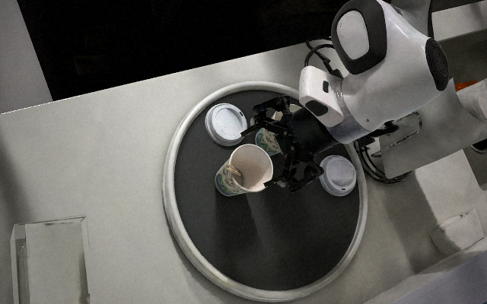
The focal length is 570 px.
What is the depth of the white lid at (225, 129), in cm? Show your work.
Physical size ≈ 8.7 cm
Edges: (225, 103), (225, 145)
Size in pixels = 145 − 103 = 42 px
Depth = focal length × physical size / size in pixels = 570 × 8.7 / 42 = 118.1 cm
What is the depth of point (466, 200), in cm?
140.2
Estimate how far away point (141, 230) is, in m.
1.056
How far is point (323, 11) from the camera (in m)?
2.521
